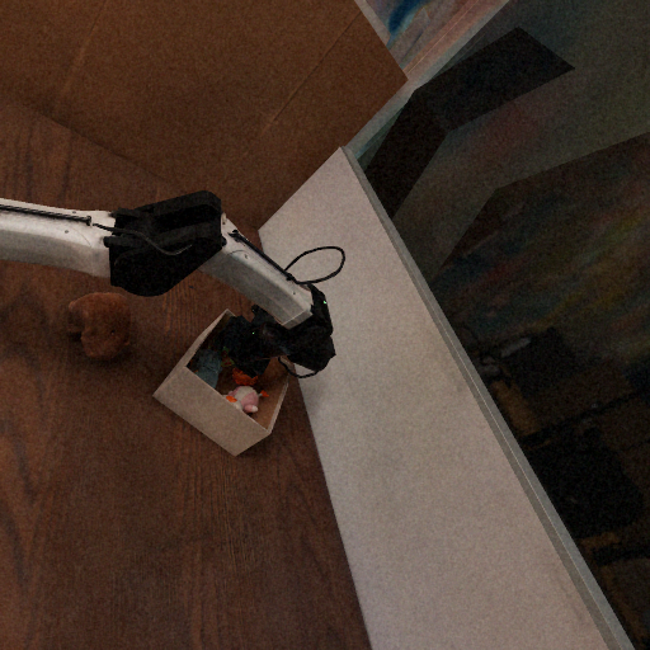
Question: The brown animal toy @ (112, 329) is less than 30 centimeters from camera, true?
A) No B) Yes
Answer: A

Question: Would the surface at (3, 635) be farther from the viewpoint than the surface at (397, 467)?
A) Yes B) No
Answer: B

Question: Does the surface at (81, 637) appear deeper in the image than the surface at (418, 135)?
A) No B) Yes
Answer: A

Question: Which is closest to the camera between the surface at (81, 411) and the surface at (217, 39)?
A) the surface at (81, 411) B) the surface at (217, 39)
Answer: A

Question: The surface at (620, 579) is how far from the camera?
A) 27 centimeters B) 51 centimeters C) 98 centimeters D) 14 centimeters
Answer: B

